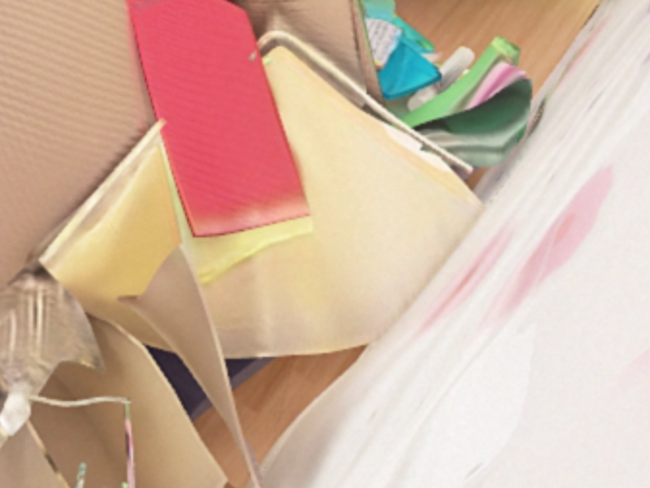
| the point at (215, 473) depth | 91.4 cm |
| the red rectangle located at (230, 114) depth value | 110.4 cm |
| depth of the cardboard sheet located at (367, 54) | 118.3 cm |
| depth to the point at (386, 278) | 109.2 cm |
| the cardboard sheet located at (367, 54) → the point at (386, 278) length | 19.6 cm |
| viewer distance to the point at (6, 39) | 107.0 cm |
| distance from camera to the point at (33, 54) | 107.4 cm |
